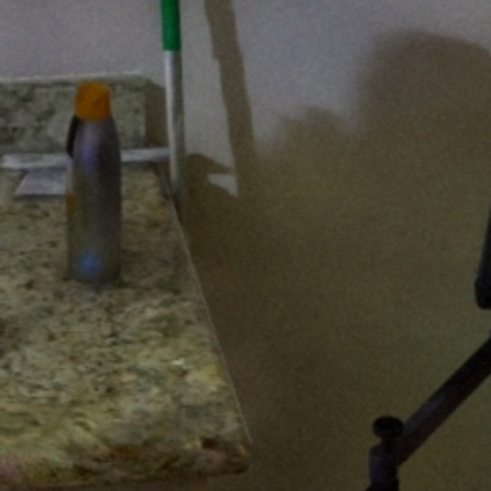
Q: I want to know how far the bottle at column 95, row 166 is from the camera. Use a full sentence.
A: Along the camera's viewing axis, the bottle at column 95, row 166 is 8.6 feet out.
